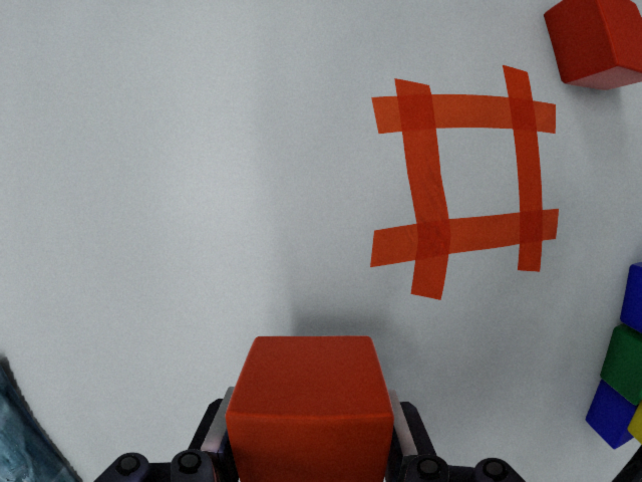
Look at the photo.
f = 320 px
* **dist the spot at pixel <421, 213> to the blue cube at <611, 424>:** 0.255 m
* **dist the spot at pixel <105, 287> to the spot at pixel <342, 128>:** 0.163 m
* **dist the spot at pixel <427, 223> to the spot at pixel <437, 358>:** 0.081 m
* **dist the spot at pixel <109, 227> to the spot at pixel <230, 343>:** 0.096 m
